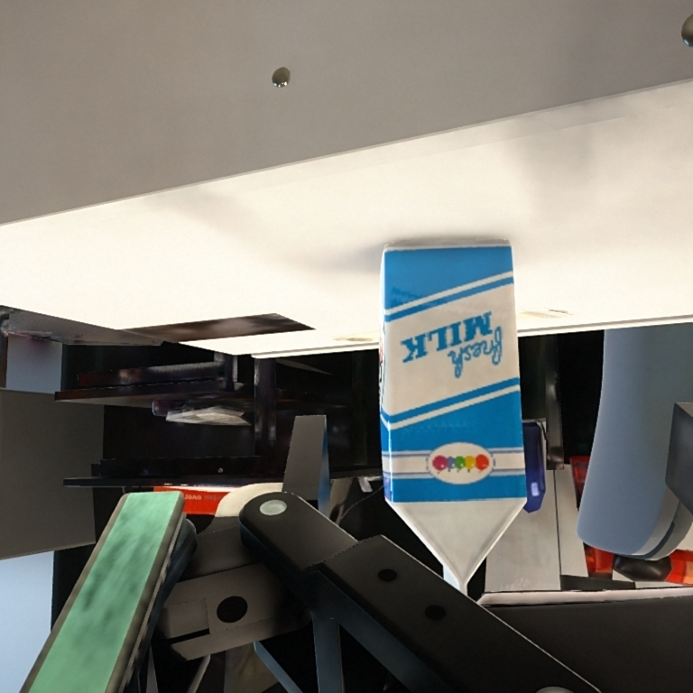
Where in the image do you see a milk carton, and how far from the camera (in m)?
(449, 306), 0.200 m

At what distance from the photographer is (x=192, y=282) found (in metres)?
0.250

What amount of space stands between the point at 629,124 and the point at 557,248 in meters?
0.085

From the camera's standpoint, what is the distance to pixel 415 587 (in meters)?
0.087

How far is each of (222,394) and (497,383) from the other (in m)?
1.236

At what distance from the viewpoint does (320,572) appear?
9.2 centimetres

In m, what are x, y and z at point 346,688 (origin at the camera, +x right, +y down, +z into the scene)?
(0.000, 0.048, 0.095)

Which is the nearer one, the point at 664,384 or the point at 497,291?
the point at 497,291

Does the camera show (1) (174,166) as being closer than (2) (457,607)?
No

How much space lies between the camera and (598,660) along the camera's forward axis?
0.274ft

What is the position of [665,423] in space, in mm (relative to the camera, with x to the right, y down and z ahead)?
(369, 89, 793)

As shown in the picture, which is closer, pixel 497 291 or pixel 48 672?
pixel 48 672

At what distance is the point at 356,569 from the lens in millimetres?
91

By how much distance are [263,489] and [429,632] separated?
0.190ft

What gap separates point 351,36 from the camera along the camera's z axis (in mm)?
142

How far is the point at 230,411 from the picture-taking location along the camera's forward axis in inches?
52.37

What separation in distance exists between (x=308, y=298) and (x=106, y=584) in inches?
7.68

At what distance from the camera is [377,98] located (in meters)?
0.137
